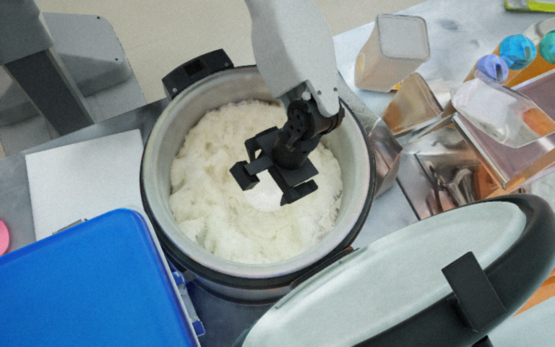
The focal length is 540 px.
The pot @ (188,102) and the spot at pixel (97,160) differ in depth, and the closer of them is the pot @ (188,102).
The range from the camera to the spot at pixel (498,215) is 584 millimetres.
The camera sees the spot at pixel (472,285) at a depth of 398 millimetres.
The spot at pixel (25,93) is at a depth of 1504 millimetres.
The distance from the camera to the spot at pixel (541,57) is 1123 millimetres.
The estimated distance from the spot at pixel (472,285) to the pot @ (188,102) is 625 millimetres.
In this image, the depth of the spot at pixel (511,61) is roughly 1086 millimetres.
